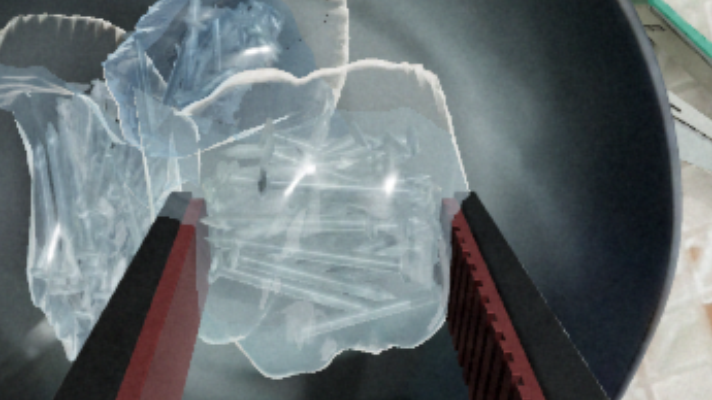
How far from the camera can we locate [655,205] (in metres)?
0.13

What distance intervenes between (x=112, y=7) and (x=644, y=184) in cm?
14.5

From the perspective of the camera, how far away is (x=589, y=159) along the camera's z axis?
0.15m

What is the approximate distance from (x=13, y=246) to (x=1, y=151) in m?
0.03

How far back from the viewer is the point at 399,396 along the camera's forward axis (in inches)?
7.37

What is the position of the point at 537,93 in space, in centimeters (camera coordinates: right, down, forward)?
(4.8, -2.9, 15.1)

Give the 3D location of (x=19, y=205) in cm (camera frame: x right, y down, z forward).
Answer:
(-10.3, 0.1, 16.3)

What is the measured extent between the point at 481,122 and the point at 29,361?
0.15m

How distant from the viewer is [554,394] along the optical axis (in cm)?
7.9

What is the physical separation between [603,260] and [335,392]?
0.10 m

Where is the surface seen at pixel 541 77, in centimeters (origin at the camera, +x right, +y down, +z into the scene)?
(4.8, -3.2, 14.6)

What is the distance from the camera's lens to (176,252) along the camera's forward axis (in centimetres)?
10.2

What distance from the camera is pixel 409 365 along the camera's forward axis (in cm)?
18.9

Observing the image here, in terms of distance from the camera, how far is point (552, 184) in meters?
0.16

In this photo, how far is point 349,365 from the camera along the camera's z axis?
0.19 m

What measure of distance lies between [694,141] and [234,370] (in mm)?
159

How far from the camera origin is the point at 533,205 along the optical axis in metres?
0.17

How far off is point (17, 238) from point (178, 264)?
0.10 metres
